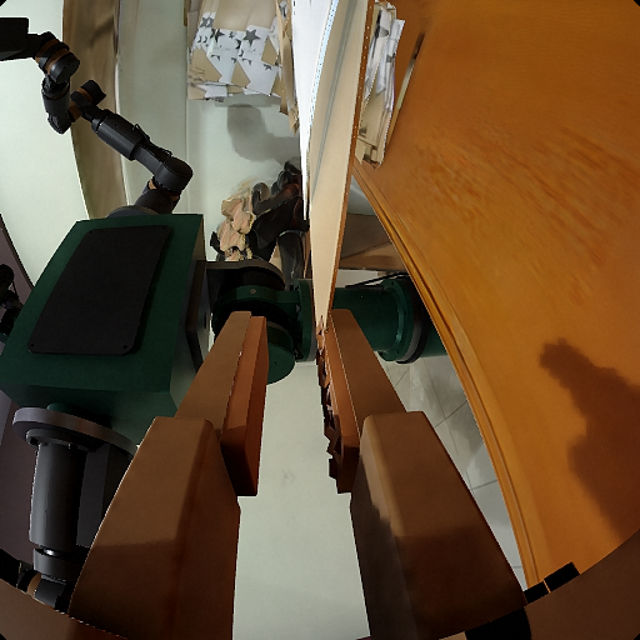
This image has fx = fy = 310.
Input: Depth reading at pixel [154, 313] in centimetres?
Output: 31.3
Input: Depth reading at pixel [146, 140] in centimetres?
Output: 55.5
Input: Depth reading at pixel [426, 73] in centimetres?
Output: 24.9
